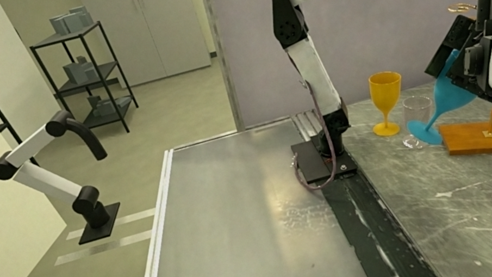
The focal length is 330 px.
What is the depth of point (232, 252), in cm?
71.2
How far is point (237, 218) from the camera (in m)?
0.798
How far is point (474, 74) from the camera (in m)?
0.392
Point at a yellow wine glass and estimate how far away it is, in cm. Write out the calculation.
Pixel: (378, 86)
Endpoints: (385, 71), (385, 136)
Apparent size = 136 - 71 = 65 px
Physical size ≈ 18.4 cm
Depth = focal length · physical size / apparent size = 330 · 18.4 / 65 = 93.4 cm
